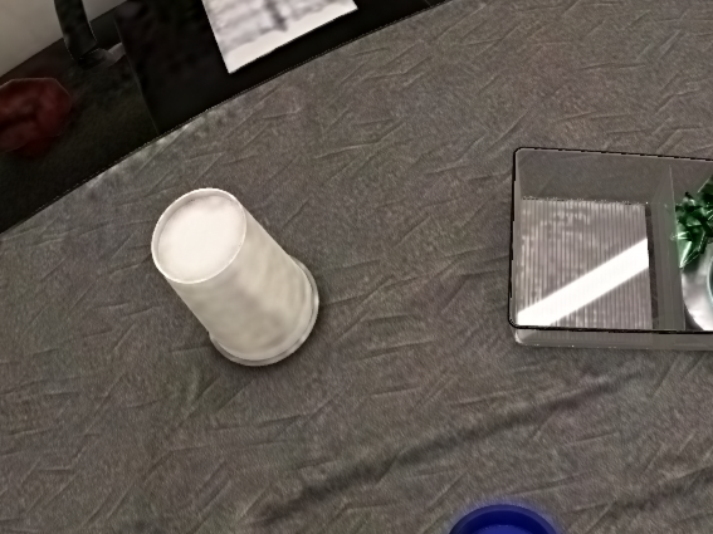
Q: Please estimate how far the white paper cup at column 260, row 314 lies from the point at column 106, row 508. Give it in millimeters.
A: roughly 199 mm
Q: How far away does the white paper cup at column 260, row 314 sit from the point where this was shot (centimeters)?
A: Looks like 38.7 cm.
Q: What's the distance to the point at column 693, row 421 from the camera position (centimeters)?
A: 36.2 cm or so.
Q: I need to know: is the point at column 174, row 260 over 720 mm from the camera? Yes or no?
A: No
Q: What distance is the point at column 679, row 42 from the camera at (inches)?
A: About 19.3 in.
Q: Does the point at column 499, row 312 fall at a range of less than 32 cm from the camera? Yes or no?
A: No
